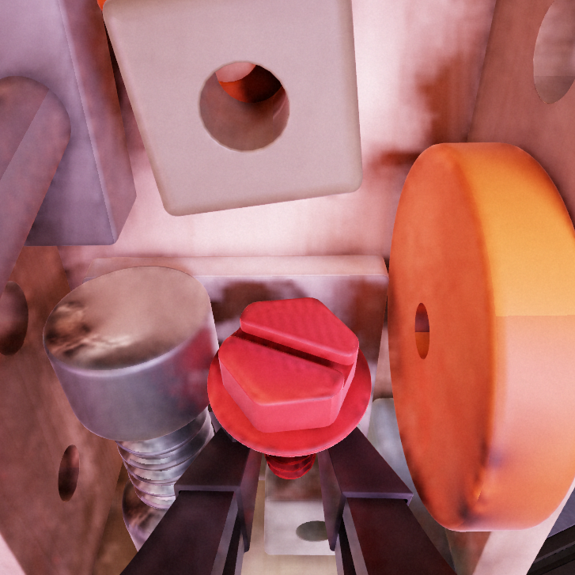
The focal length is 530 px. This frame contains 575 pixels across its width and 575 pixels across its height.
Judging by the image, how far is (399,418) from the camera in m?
0.128

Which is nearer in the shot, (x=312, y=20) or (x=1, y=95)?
(x=312, y=20)

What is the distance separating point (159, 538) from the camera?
0.093 metres

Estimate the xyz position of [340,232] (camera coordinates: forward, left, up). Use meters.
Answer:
(0.134, -0.013, 0.014)

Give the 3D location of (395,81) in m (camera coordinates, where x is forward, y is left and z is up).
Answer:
(0.112, -0.023, 0.044)

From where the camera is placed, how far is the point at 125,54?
6.3cm

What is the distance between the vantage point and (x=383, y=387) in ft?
0.556

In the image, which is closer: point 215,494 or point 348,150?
point 348,150

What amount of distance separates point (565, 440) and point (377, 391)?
0.327 ft

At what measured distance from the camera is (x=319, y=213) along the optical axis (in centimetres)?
13.1

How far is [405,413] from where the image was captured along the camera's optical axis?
0.122 meters

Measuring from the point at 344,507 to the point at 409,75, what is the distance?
0.089m

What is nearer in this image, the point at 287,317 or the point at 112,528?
the point at 287,317

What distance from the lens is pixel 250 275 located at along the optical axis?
0.428ft

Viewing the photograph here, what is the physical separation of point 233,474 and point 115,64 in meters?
0.087

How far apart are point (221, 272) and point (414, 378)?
5.2cm

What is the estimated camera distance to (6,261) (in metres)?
0.072

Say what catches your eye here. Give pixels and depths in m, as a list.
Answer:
- orange wheel (527, 287): 0.071 m
- light grey-beige cube nut (178, 54): 0.063 m
- red slotted screw (262, 388): 0.098 m
